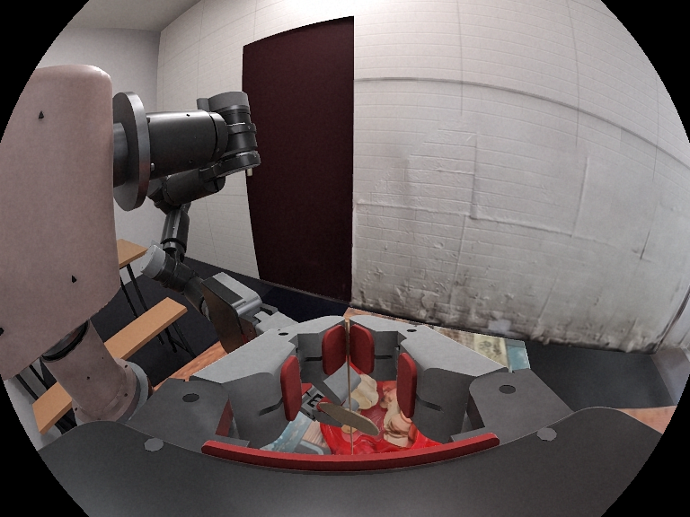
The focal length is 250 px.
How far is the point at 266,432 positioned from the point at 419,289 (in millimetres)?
1627

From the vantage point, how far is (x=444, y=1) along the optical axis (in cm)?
77.6

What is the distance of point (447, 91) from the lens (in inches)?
41.28

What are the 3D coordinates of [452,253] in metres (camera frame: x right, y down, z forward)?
(0.652, -0.030, 1.427)

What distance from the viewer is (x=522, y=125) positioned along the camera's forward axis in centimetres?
95.9

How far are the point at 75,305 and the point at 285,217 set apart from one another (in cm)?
171.9

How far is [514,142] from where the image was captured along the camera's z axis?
1020 mm

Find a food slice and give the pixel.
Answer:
(347, 419)

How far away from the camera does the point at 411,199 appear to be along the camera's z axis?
1.397 metres

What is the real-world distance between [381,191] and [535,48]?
130.5 cm

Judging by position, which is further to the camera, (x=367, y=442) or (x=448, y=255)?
(x=448, y=255)

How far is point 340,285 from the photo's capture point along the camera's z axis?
188.7 centimetres

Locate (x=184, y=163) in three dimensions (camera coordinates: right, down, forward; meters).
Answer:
(-0.236, -0.139, 0.298)

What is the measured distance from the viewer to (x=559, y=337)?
1292mm

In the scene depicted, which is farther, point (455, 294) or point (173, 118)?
point (455, 294)

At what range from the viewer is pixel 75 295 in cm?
14.0

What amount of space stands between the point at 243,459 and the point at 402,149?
4.776 ft

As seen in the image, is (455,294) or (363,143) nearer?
(363,143)
